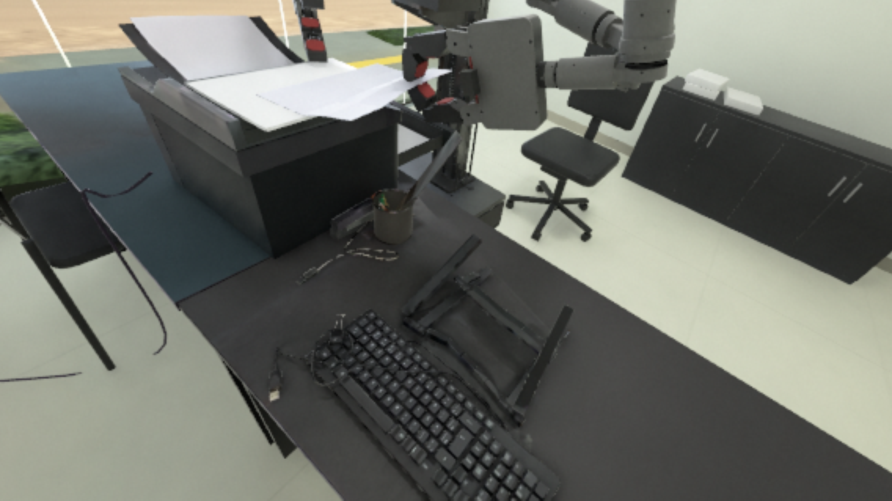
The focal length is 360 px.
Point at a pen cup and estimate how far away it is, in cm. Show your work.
Pixel: (401, 228)
Edge pixels: (393, 188), (393, 245)
Span in pixels = 245 - 188 = 57 px
True span ≈ 13.2 cm
Distance from the camera = focal length * true span / span in pixels = 360 * 13.2 / 57 = 83.4 cm
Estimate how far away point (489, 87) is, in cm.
62.2
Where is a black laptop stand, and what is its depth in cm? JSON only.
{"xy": [515, 402], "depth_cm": 57.9}
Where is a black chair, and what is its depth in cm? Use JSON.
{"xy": [52, 211], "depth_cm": 107.2}
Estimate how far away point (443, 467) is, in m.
0.504
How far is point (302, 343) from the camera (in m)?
0.621
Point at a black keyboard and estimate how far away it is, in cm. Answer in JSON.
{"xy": [457, 457], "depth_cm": 51.4}
